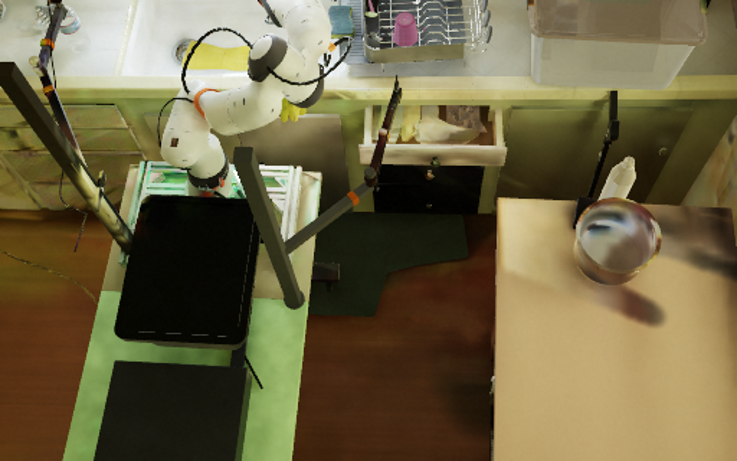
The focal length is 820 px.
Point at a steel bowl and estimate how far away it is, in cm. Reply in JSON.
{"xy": [613, 252], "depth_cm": 222.5}
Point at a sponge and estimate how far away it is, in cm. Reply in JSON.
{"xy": [338, 12], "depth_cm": 258.1}
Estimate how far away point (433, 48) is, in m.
2.441
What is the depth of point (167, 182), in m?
2.534
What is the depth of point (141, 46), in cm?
275.3
